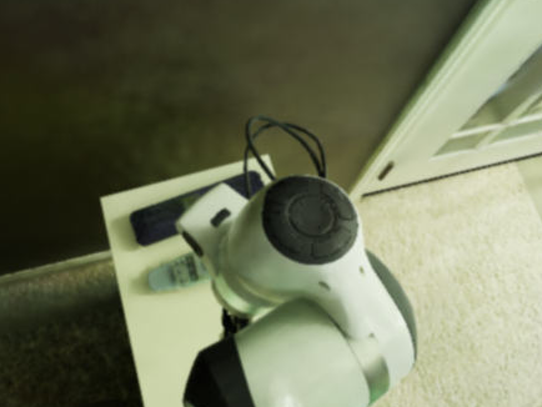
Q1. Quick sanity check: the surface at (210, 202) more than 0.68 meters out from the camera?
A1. no

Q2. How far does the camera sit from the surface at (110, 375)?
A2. It's about 1.44 meters away.

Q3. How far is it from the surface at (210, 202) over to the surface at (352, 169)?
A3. Just about 0.87 meters.

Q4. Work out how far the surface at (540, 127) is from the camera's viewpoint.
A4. Estimated at 1.45 meters.

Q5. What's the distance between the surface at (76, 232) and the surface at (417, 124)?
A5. Close to 0.78 meters.

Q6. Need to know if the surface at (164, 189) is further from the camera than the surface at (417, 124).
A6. no

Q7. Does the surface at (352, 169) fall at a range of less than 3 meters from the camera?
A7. yes

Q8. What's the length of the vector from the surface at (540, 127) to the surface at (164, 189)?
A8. Just about 1.08 meters.

